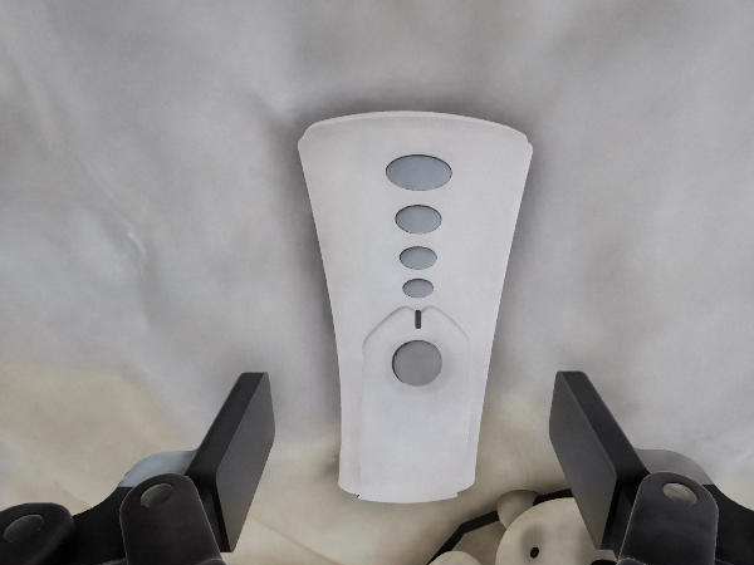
wrist frame vert delta from the gripper axis to the white remote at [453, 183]: up: 0.054 m
the point at [83, 107] side relative to gripper (left/right): left
the point at [481, 550] alignment move from the gripper axis: right: 0.032 m, down: 0.109 m
tool-frame move to the point at [76, 196]: left: 0.093 m, up: 0.048 m, forward: 0.019 m
